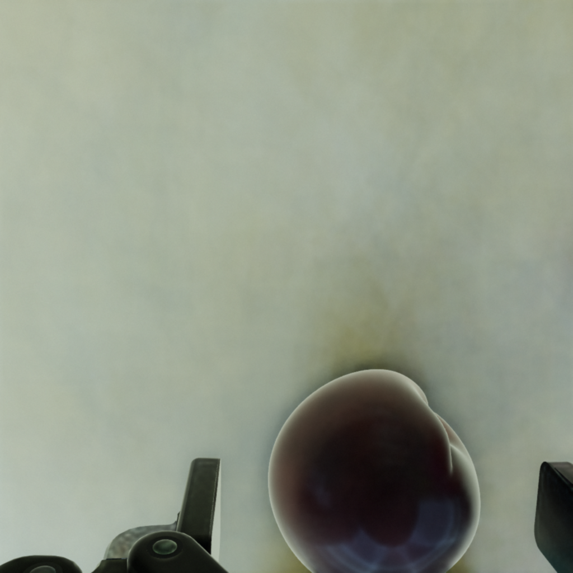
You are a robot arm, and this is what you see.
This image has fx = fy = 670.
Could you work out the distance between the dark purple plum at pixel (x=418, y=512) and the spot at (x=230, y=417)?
6.9 centimeters

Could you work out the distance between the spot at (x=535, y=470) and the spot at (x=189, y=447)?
10.5 centimeters

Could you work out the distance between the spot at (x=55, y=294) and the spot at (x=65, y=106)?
5.2 centimeters

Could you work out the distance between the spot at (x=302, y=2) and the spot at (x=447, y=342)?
10.3 centimeters

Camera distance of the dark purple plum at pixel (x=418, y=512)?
14.4 centimeters

